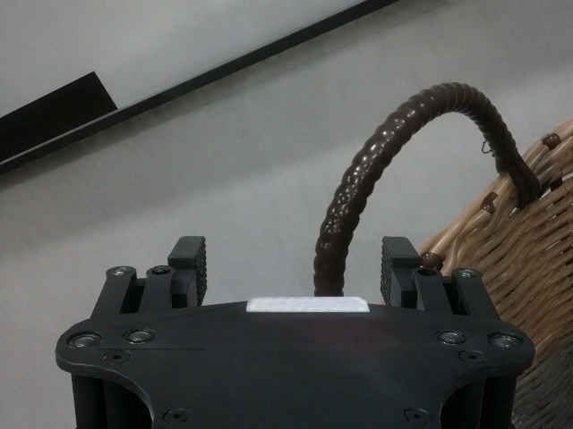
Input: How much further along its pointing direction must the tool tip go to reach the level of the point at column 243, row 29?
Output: 16.0 in
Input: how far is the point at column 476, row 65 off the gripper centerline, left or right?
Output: right by 6.6 in
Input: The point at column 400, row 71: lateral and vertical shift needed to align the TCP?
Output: right by 4.1 in, then up by 1.4 in
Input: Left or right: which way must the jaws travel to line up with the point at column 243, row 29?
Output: left
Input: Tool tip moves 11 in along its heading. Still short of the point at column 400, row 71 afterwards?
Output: yes
